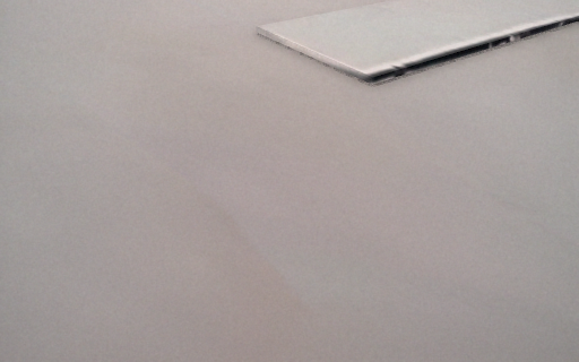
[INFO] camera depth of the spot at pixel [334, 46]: 13.6 inches.
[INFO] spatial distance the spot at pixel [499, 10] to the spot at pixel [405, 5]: 2.6 inches.
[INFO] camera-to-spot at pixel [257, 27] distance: 14.9 inches.
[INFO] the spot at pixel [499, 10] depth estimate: 16.8 inches.
